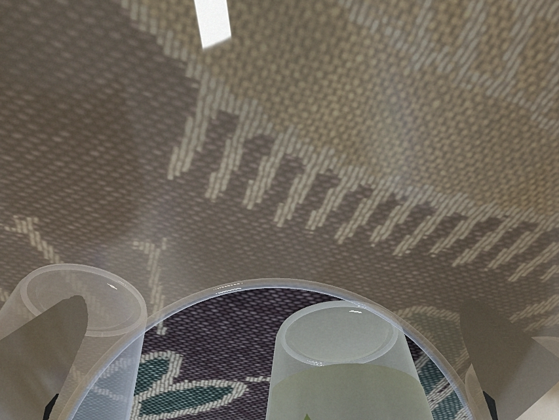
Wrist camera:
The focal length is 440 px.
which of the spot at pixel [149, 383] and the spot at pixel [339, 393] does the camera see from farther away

spot at pixel [149, 383]

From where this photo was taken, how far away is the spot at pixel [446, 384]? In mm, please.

227

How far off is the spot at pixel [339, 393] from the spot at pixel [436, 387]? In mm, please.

111

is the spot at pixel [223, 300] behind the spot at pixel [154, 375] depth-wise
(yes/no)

No.

